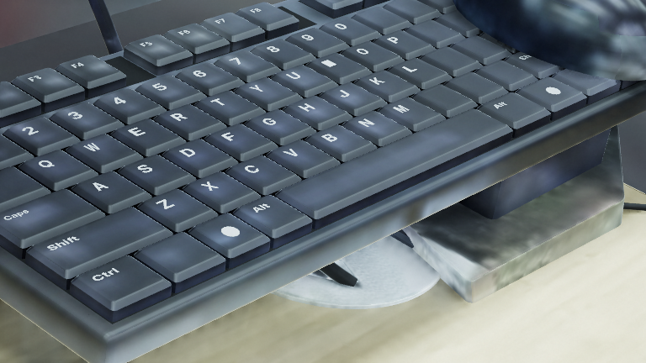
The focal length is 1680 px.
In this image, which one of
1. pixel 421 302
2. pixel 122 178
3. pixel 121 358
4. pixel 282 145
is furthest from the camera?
pixel 421 302

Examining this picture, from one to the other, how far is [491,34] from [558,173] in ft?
0.22

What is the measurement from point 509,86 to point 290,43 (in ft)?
0.27

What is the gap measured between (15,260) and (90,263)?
0.02 metres

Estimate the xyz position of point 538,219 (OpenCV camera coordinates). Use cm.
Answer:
(8.4, 1.5, 65.4)

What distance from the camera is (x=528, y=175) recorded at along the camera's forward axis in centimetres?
65.4

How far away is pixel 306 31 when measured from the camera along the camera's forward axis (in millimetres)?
629

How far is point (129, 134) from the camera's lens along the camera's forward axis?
539mm

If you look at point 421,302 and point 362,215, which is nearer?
point 362,215

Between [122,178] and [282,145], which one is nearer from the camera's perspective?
[122,178]

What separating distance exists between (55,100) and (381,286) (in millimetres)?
141

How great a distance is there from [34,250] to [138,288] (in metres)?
0.03

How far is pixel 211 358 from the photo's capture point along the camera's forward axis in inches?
22.11

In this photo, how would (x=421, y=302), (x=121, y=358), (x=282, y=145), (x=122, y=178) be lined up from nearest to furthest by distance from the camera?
(x=121, y=358) < (x=122, y=178) < (x=282, y=145) < (x=421, y=302)

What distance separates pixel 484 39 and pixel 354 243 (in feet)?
0.50

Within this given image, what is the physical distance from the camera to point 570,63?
633 millimetres

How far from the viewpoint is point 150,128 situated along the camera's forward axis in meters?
0.54

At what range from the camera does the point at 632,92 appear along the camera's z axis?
0.64 metres

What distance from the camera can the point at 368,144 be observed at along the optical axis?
558mm

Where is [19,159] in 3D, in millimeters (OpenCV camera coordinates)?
(-93, -7, 516)

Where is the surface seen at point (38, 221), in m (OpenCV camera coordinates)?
(-0.082, 0.012, 0.485)

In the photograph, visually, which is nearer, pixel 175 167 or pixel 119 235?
pixel 119 235

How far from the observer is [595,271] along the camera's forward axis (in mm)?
649
